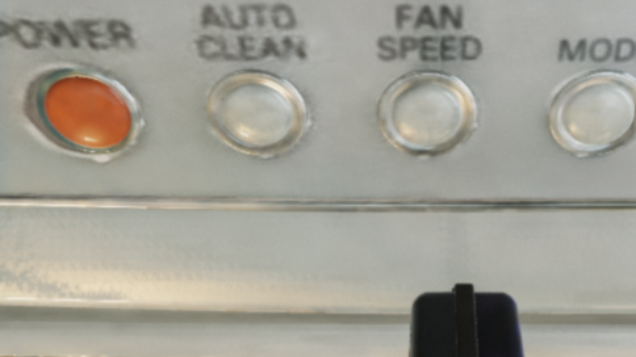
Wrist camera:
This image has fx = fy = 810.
- From the wrist camera view, how far is the surface at (150, 61) from the fingertips? Use inches.
- Roughly 2.4 inches
